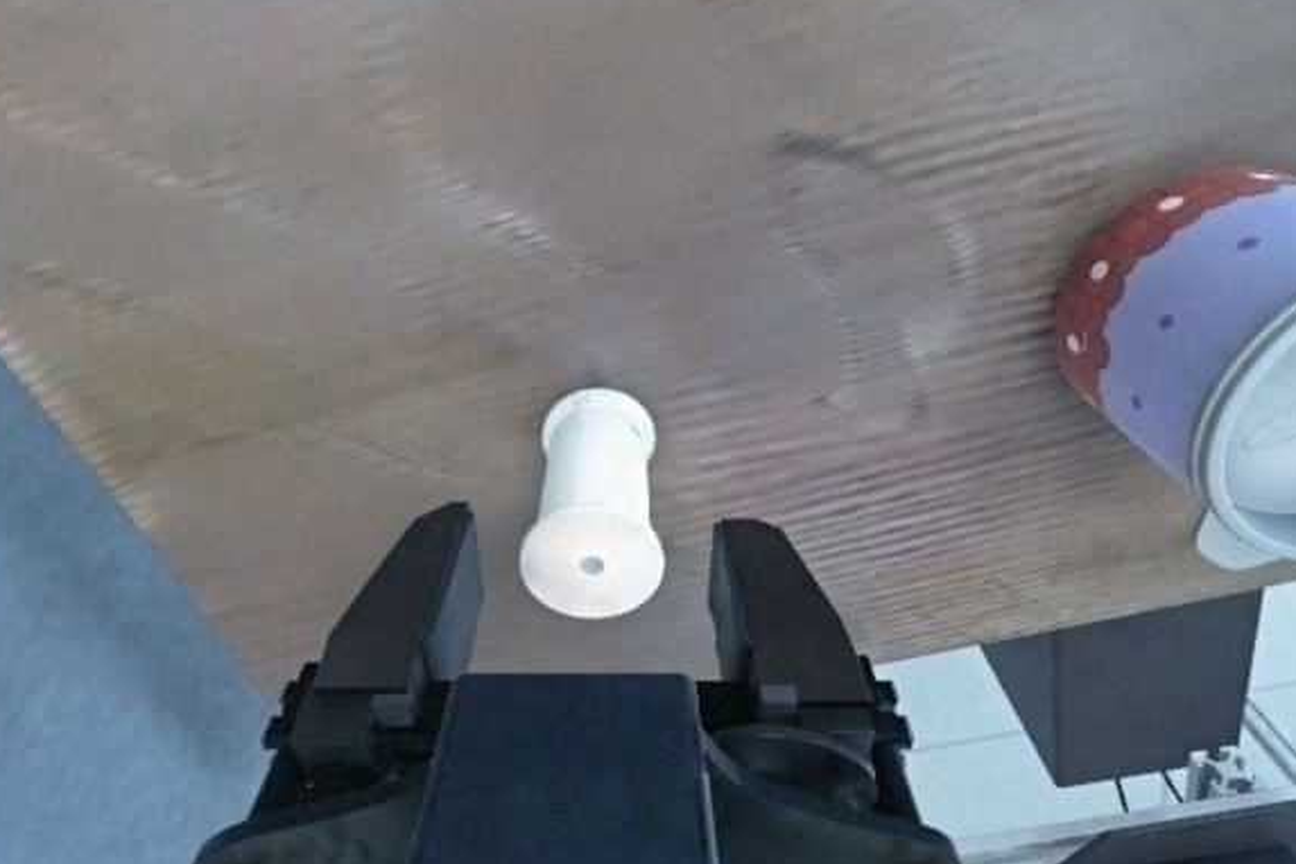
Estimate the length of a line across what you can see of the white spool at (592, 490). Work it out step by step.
True span ≈ 5.7 cm
Opposite edges: (592, 389), (592, 616)
Span in the image = 616 − 389 = 227 px
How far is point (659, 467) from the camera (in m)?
0.200
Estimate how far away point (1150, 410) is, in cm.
14.6
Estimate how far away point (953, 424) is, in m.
0.194
